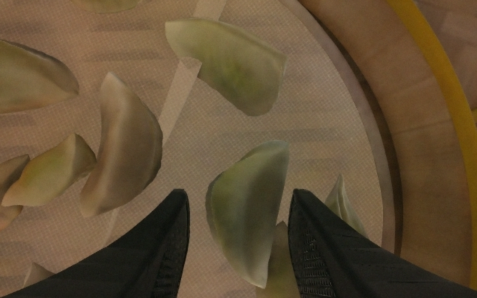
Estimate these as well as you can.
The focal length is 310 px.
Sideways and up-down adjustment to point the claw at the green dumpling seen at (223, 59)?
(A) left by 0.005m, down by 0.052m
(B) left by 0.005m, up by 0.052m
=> (B)
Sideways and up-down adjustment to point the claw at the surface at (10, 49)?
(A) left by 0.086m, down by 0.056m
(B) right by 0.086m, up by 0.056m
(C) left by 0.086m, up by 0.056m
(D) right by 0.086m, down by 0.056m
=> (C)
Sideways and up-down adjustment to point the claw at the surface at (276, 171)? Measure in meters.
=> Right by 0.015m, up by 0.012m.
